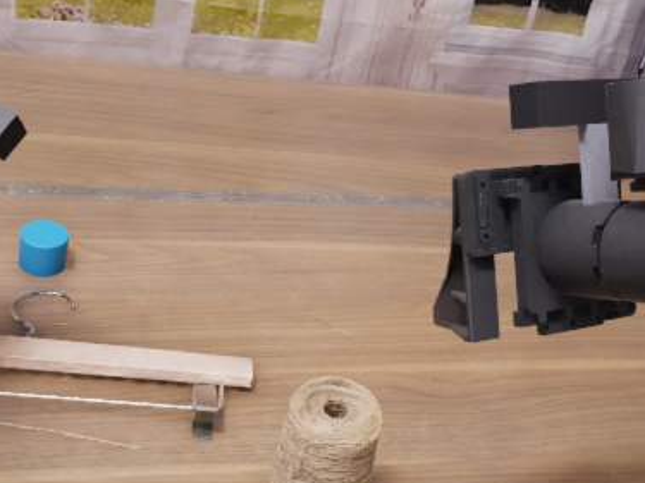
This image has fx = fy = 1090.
The depth at point x=162, y=332 is 37.8 inches.
The depth of the blue cylinder seen at x=49, y=248 is 38.2 inches.
The distance between the camera and point x=477, y=55 comes out to 56.1 inches.
Point x=128, y=210 is at a depth of 42.9 inches.
